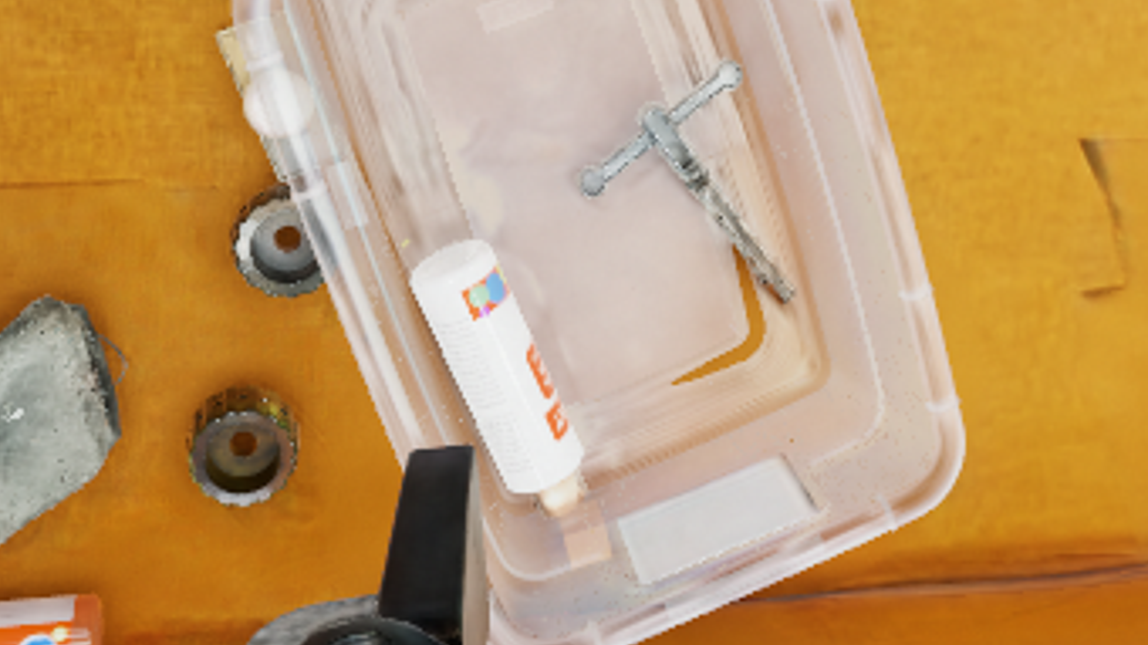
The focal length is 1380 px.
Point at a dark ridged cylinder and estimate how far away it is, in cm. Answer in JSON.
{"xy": [251, 477], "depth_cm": 77.1}
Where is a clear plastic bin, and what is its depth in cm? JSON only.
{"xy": [531, 48], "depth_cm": 77.1}
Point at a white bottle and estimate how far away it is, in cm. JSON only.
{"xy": [474, 281], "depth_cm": 74.1}
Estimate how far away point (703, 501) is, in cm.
77.5
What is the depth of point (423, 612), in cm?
11.4
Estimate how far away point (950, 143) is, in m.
0.851
